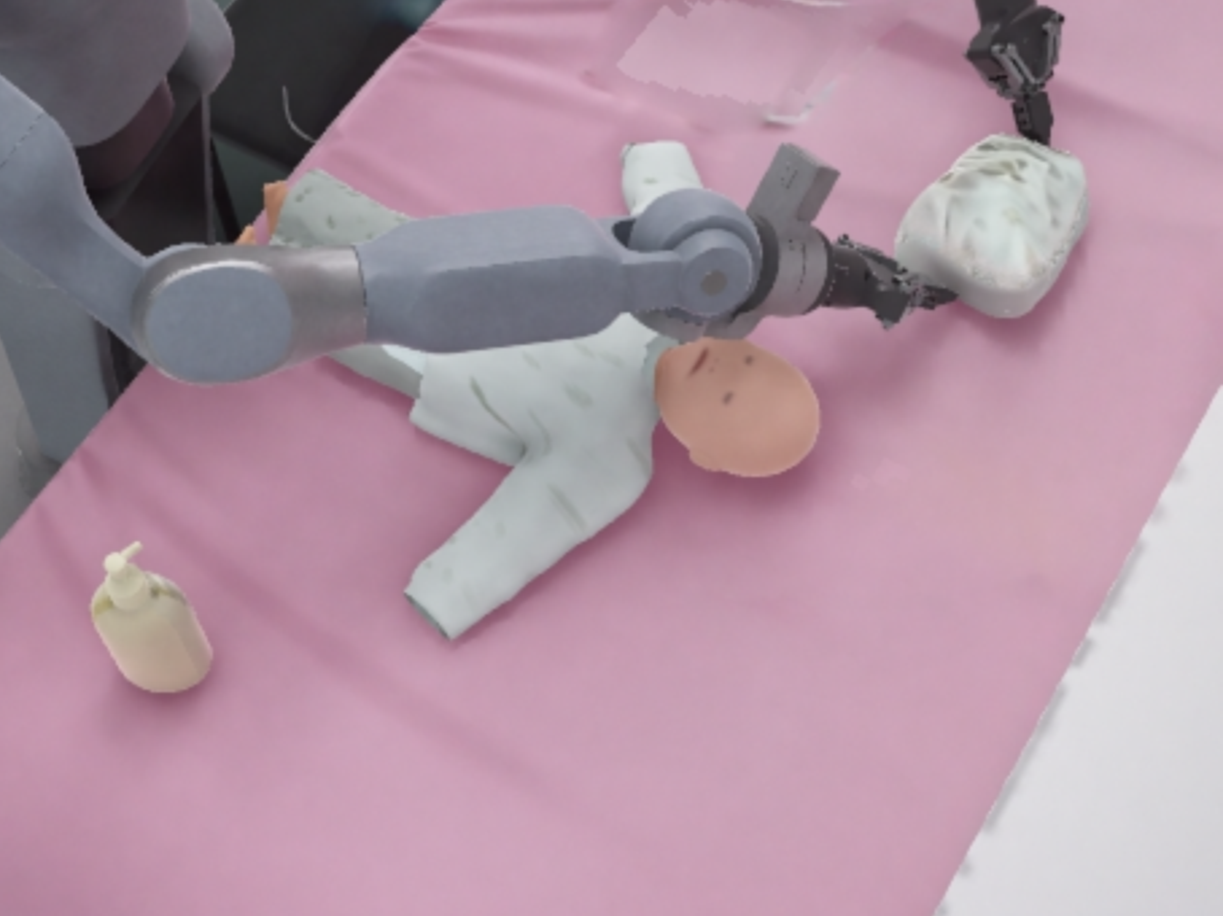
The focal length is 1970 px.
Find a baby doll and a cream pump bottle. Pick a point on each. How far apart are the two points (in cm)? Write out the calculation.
Baby doll: at (750, 416), depth ~ 149.9 cm
Cream pump bottle: at (162, 626), depth ~ 142.4 cm
Difference in the image plane ~ 45.9 cm
Depth difference = 149.9 - 142.4 = 7.5 cm
Straight-line distance = sqrt(difference in the image plane**2 + depth difference**2) = sqrt(45.9**2 + 7.5**2) = 46.5 cm
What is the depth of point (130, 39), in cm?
147.5
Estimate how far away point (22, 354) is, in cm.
187.2
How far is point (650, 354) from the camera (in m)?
1.55
